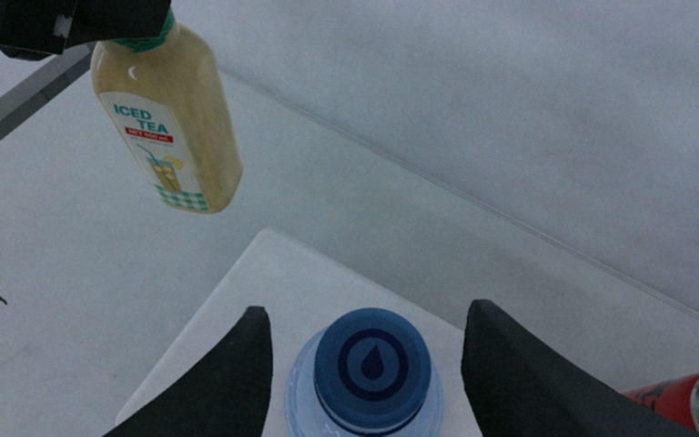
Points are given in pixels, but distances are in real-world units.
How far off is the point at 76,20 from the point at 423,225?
0.360m

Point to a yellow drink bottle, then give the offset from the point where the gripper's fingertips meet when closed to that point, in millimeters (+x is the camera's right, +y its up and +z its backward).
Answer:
(175, 92), offset (-101, 102, -134)

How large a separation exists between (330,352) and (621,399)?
0.220ft

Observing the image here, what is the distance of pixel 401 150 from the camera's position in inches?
19.68

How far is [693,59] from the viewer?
0.268m

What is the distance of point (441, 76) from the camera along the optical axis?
38.6 centimetres

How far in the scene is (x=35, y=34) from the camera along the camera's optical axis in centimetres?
14.0

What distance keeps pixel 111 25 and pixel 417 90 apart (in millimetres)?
273

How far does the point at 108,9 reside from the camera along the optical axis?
7.77 inches

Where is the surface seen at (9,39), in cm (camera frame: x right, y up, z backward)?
(-10.1, 5.3, -13.5)

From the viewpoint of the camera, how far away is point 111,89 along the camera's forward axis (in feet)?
0.812

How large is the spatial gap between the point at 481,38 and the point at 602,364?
30.8 centimetres

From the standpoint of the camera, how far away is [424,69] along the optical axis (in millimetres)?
391

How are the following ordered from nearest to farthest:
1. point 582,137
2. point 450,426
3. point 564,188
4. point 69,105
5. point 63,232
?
1. point 450,426
2. point 582,137
3. point 564,188
4. point 63,232
5. point 69,105

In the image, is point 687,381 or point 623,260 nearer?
point 687,381

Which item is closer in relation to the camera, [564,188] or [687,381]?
[687,381]

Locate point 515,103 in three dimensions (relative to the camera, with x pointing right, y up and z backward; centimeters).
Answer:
(13.3, 9.2, -36.5)

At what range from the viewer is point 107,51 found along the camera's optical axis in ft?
0.782
